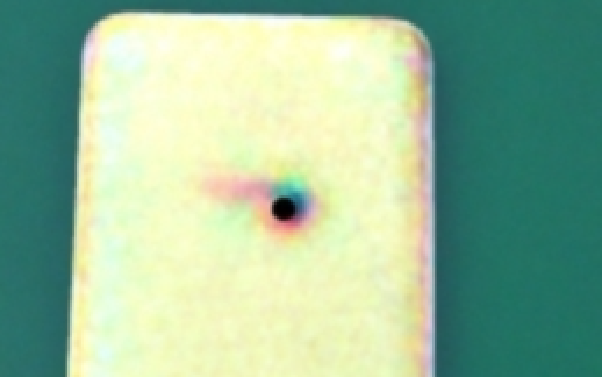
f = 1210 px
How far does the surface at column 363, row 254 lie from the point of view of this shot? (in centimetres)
It's about 16.5 cm away.
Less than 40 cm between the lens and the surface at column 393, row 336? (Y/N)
Y
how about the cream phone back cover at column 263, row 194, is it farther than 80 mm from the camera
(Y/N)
Y
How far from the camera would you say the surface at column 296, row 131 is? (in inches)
It's about 6.6 in away.
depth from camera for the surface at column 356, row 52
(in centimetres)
Maybe 16.9 cm.
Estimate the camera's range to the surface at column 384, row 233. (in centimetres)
Estimated at 16.6 cm.
